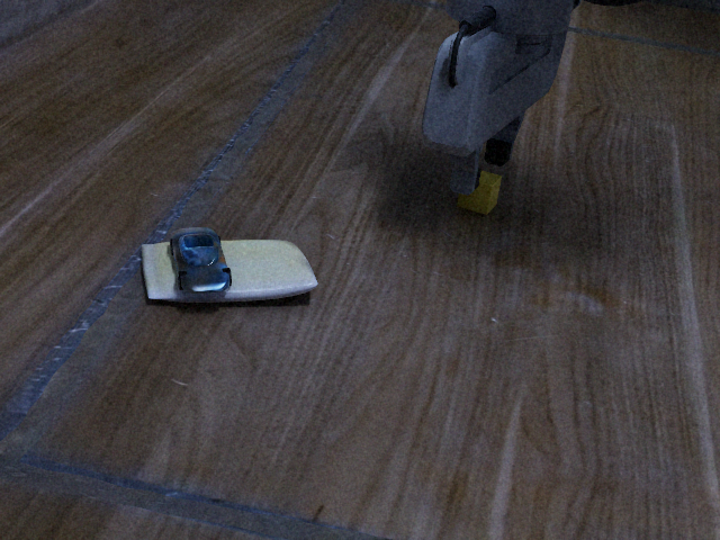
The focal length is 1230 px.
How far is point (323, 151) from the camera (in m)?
1.009
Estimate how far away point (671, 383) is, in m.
0.736
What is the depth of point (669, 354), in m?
0.768
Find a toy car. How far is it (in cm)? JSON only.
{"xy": [205, 262], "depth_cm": 74.7}
